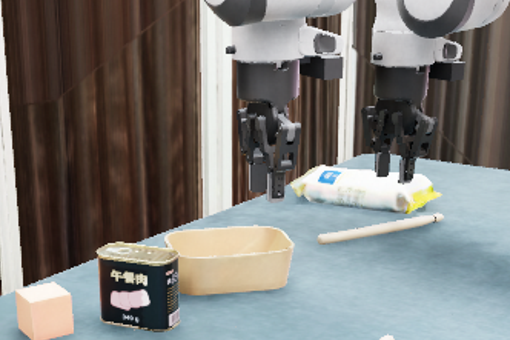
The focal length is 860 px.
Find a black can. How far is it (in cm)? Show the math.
Pixel: (137, 291)
Edges: (138, 245), (138, 328)
Size in the image = 328 − 245 = 83 px
True size ≈ 10.2 cm
Distance from the camera = focal length × true size / size in the image = 860 × 10.2 / 83 = 105.7 cm
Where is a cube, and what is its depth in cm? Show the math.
Pixel: (43, 302)
Edges: (39, 284), (50, 338)
Size in the image = √((50 − 39)² + (338 − 284)²) = 55 px
True size ≈ 6.7 cm
Distance from the camera = focal length × true size / size in the image = 860 × 6.7 / 55 = 104.8 cm
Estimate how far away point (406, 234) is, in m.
1.334
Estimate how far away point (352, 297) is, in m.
1.100
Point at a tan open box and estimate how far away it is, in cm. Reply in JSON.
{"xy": [238, 271], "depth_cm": 111.2}
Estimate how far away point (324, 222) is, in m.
1.407
